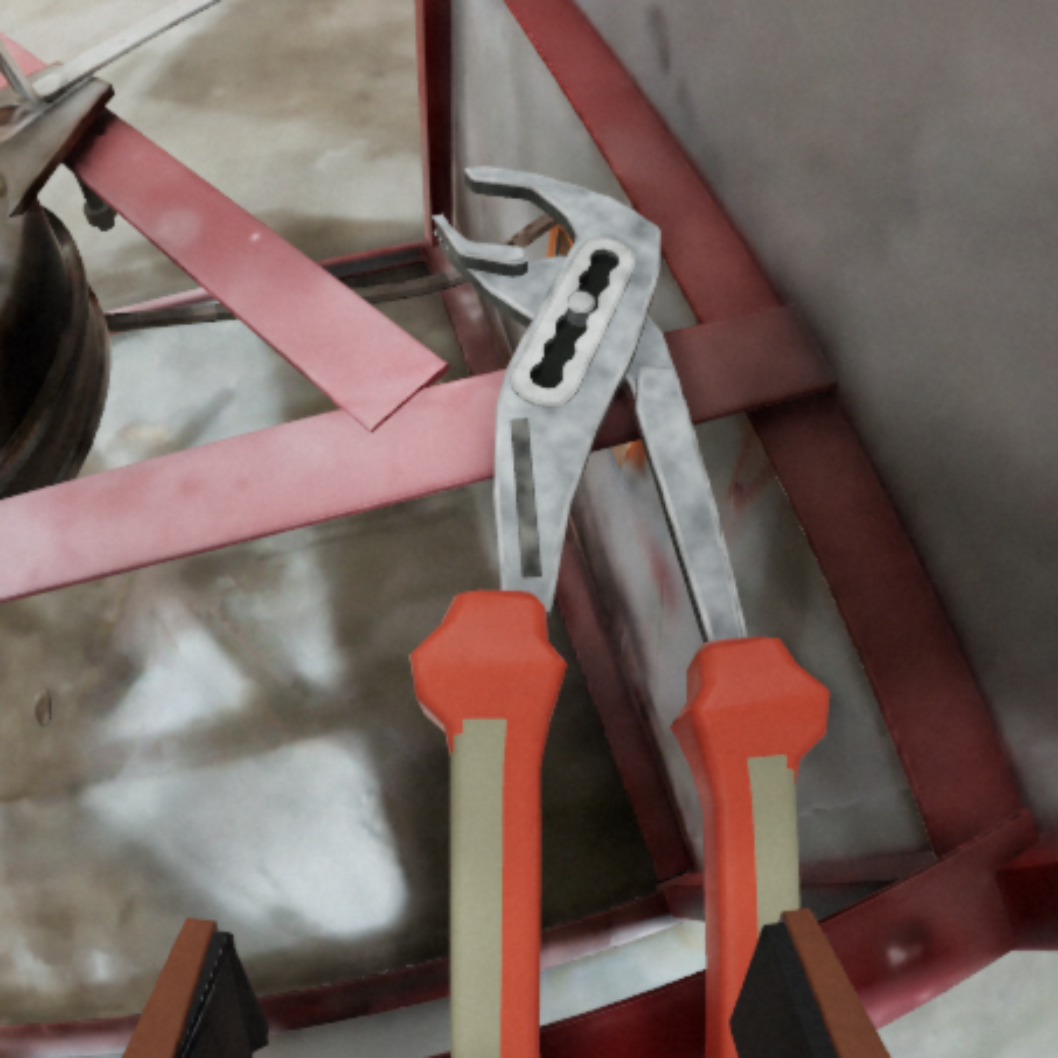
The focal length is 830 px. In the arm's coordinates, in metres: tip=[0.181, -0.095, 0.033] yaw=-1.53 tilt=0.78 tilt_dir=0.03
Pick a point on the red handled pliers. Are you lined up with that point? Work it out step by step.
Red handled pliers: pixel (610, 346)
Where the gripper would land if lowered straight down: (490, 966)
Error right in the image ≈ 0.032 m
Error up in the image ≈ 0.138 m
Image right, in the arm's axes = (cos(yaw), sin(yaw)) = (cos(-1.53), sin(-1.53)) = (0.041, -0.999)
Image up, in the arm's axes = (-sin(yaw), cos(yaw)) = (0.999, 0.041)
Move = error right * image right + error up * image up = 0.032 * (0.041, -0.999) + 0.138 * (0.999, 0.041) = (0.139, -0.026) m
Target = tip + move = (0.181, -0.095) + (0.139, -0.026) = (0.320, -0.121) m
Distance to move = sqrt(0.139^2 + (-0.026)^2) = 0.141 m
Lined up (within 0.02 m)? 0.141 >= 0.02, so no
